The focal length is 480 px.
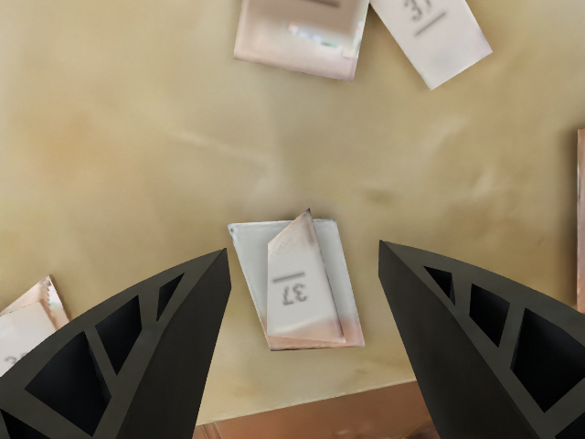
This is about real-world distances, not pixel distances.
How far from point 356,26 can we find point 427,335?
0.279 feet

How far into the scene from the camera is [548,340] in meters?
0.075

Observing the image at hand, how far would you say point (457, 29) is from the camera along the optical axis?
0.133m

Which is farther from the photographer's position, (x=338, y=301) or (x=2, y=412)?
(x=338, y=301)

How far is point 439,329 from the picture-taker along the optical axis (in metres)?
0.081

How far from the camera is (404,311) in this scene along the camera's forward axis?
10.1cm

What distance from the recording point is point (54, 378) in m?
0.074

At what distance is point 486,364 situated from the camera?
0.066 metres

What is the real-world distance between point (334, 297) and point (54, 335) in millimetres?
105

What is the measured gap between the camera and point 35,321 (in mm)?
165

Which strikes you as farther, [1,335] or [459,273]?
[1,335]

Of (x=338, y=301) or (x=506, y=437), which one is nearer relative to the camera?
(x=506, y=437)

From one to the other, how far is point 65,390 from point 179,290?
26 mm

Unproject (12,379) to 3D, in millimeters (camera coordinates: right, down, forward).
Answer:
(-40, 23, 69)

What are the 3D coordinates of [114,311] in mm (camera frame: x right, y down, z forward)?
(-31, 16, 85)

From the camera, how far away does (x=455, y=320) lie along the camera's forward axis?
7.5 centimetres
